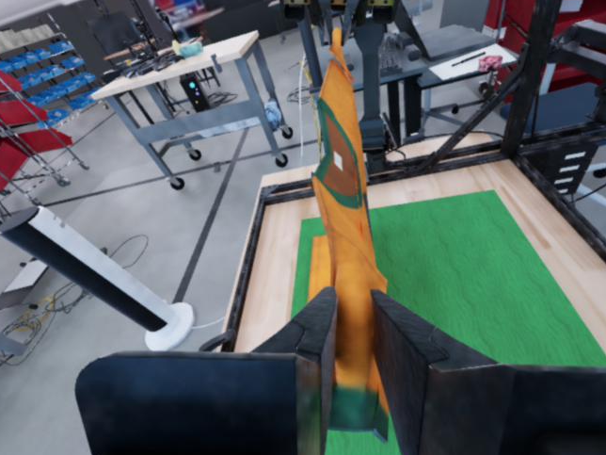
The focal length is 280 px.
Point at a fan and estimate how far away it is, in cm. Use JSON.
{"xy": [42, 229], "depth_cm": 105.5}
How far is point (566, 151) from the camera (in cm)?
74.2
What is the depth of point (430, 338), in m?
0.067
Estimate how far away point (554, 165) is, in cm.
77.5
